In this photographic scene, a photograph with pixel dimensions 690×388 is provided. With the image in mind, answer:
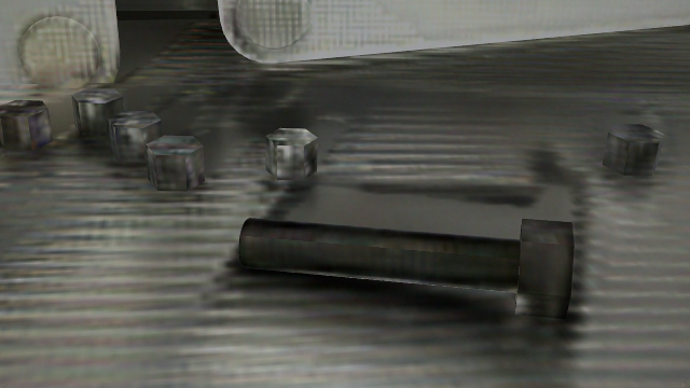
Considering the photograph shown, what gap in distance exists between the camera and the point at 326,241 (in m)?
0.173

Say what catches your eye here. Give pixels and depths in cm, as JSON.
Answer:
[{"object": "hexagonal nut", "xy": [292, 158], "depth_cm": 22.0}, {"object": "long bolt", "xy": [538, 261], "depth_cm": 16.2}]

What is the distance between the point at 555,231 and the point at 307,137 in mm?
80

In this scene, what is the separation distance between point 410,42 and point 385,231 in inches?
5.77

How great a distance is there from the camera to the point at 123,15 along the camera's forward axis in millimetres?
384

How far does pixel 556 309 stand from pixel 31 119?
14.9cm

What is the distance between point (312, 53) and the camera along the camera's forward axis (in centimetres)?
30.1

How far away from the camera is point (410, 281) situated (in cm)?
17.2

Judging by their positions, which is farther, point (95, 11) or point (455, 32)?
point (455, 32)

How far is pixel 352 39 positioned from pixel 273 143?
9.4cm

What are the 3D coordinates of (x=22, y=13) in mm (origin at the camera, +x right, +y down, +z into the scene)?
(-104, -58, 272)

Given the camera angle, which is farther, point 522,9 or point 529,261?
point 522,9

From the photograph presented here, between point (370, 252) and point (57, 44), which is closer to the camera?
point (370, 252)

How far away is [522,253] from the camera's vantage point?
0.533 feet

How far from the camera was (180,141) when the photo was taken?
218 millimetres

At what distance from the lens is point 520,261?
0.163 meters

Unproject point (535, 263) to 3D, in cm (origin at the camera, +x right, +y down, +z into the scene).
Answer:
(3.6, 1.3, 16.2)

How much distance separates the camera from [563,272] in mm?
161
